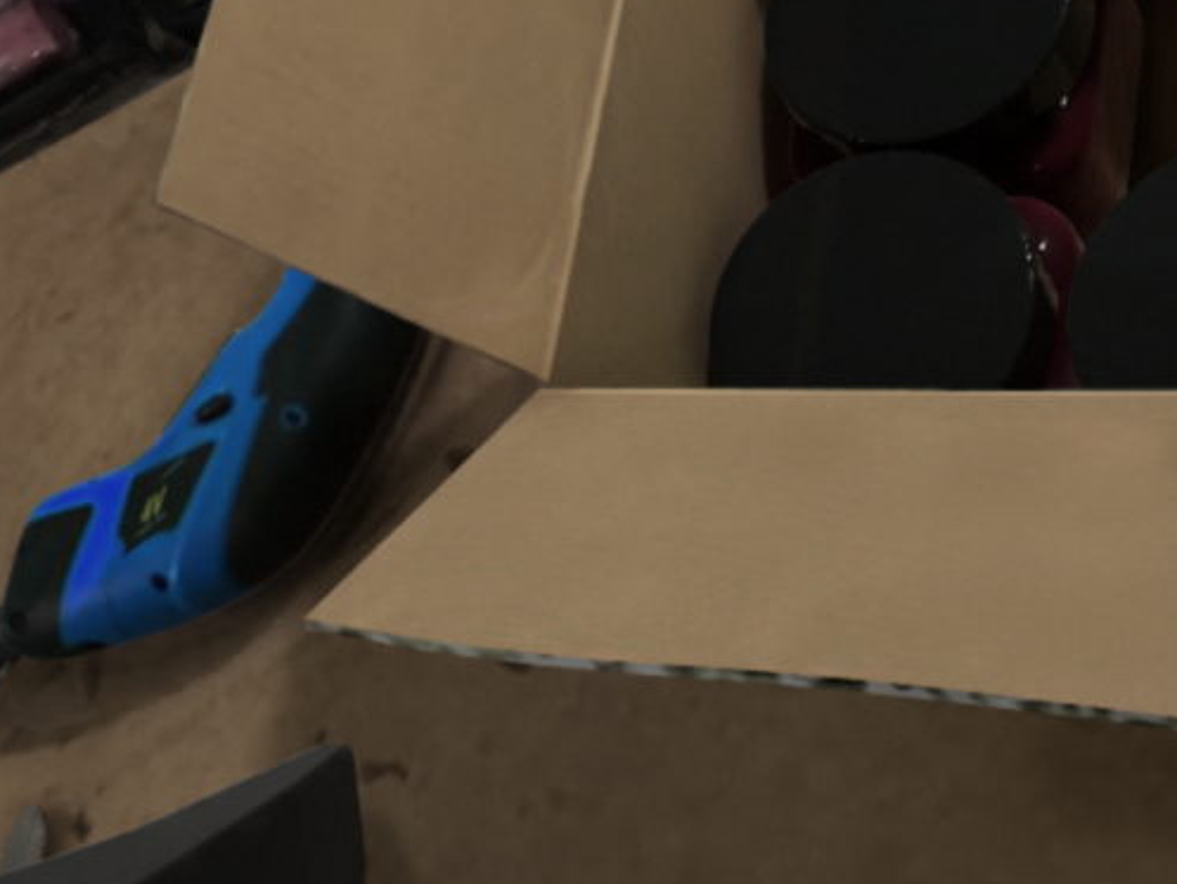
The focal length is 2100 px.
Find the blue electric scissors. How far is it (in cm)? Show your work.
Location: (344, 361)
Edge pixels: (132, 461), (255, 590)
Apparent size = sqrt((255 - 132)^2 + (590 - 461)^2) = 178 px
Actual size ≈ 5.2 cm
Distance from the camera = focal length * actual size / apparent size = 2100 * 5.2 / 178 = 61.3 cm
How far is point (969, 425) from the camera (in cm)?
41.1
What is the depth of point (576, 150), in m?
0.476
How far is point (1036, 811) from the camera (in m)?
0.524
